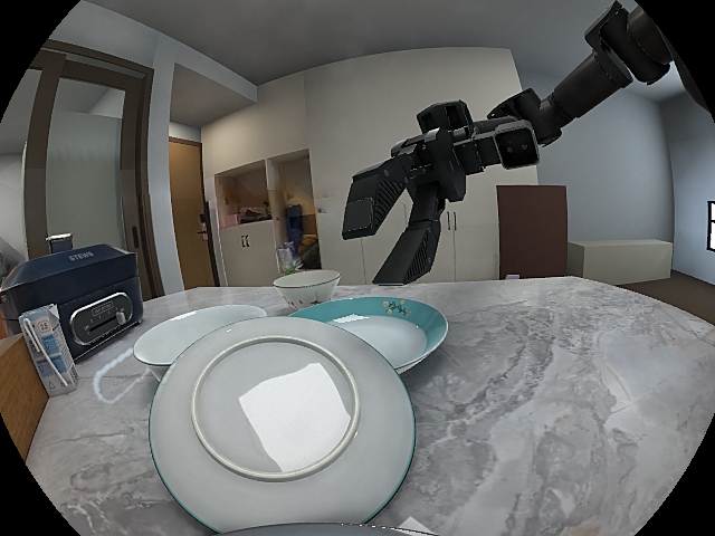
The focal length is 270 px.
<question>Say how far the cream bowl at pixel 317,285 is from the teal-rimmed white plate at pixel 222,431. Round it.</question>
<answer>The distance of the cream bowl at pixel 317,285 from the teal-rimmed white plate at pixel 222,431 is about 27 cm.</answer>
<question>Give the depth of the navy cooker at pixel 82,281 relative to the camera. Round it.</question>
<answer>The scene depth at the navy cooker at pixel 82,281 is 27 cm.</answer>
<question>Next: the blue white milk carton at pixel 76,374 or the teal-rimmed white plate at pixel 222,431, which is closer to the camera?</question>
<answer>Between the teal-rimmed white plate at pixel 222,431 and the blue white milk carton at pixel 76,374, the nearer to the camera turns out to be the teal-rimmed white plate.</answer>
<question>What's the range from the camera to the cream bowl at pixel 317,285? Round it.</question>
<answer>The camera sees the cream bowl at pixel 317,285 at a depth of 38 cm.</answer>
